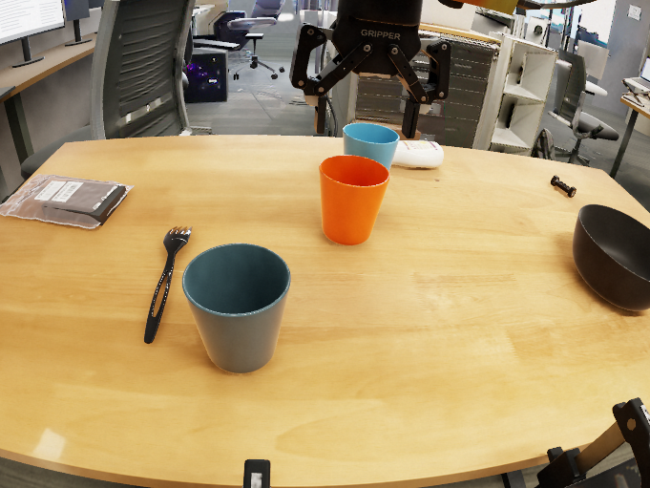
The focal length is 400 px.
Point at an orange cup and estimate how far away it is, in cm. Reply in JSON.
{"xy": [345, 207], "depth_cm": 40.3}
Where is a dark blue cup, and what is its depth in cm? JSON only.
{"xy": [245, 328], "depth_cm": 25.8}
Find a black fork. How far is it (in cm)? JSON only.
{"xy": [169, 242], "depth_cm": 41.7}
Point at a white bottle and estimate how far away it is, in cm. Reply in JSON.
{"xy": [410, 151], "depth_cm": 59.0}
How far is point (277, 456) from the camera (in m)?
0.26
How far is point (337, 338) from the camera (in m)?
0.34
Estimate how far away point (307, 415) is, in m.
0.28
